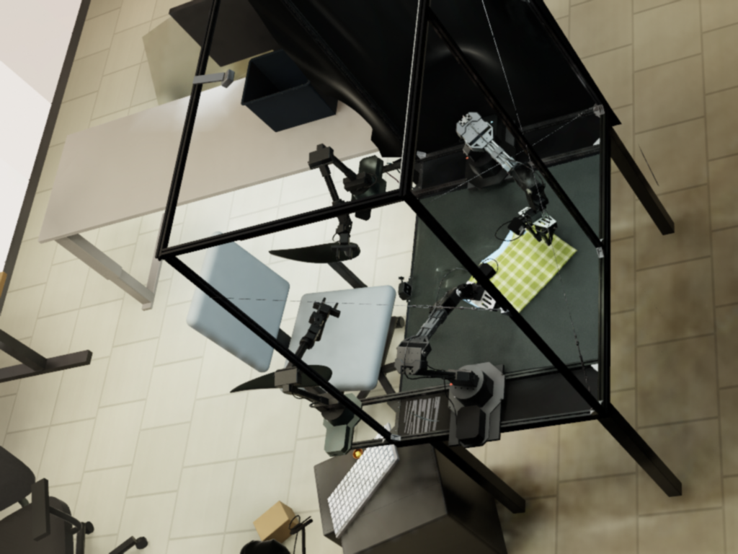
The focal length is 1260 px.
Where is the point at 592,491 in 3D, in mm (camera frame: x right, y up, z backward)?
(829, -797, -4696)

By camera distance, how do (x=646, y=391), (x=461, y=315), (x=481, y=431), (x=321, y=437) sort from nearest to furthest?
(x=481, y=431)
(x=461, y=315)
(x=646, y=391)
(x=321, y=437)

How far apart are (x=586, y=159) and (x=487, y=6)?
688 mm

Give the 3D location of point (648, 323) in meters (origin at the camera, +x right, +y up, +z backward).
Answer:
(1.092, -0.181, -4.930)

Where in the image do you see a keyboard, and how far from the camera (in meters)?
(366, 476), 4.592 meters

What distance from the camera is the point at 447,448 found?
14.281 ft

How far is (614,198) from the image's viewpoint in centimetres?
532.1

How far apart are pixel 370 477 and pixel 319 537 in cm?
77.2

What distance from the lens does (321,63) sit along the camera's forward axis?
14.914 ft

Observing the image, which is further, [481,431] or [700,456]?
[700,456]

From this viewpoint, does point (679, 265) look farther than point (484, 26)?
Yes

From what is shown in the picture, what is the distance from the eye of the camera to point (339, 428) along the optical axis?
4402 mm

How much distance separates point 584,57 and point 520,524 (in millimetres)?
2243

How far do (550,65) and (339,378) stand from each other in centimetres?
149.4

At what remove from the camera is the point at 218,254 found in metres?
4.938

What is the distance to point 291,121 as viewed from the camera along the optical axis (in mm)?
5446

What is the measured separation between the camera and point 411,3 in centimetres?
423.1

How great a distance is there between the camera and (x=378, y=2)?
4.241 meters
